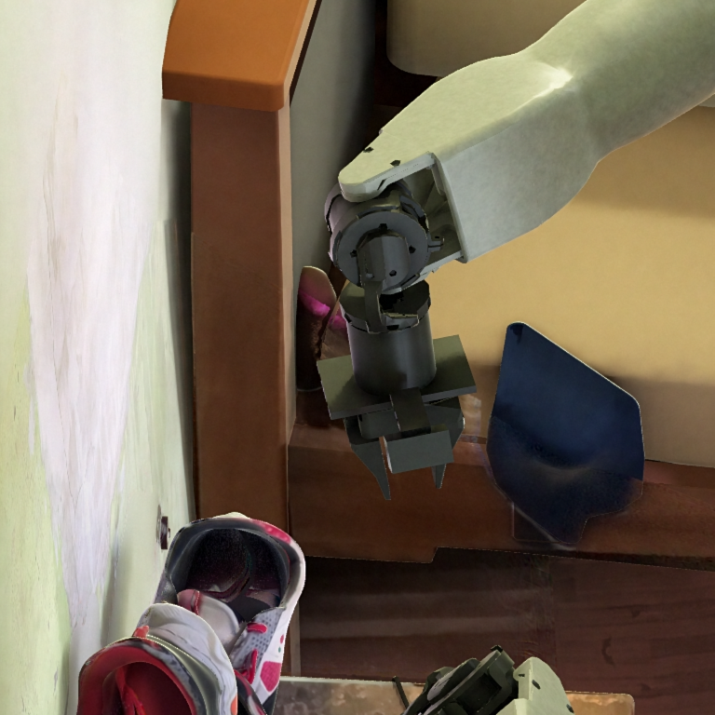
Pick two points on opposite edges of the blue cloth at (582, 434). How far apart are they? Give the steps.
Real span ≈ 15.0 cm
Edge pixels: (487, 427), (643, 440)
Span in pixels = √((643 − 487)² + (440 − 427)²) = 157 px
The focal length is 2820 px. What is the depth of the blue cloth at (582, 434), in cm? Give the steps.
Distance = focal length × real span ÷ span in pixels = 2820 × 15.0 ÷ 157 = 269.4 cm
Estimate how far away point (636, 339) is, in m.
2.753
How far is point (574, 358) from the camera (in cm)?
272.5
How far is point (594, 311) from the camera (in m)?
2.781
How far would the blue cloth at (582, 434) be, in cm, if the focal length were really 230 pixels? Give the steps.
Distance = focal length × real span ÷ span in pixels = 230 × 15.0 ÷ 157 = 22.0 cm
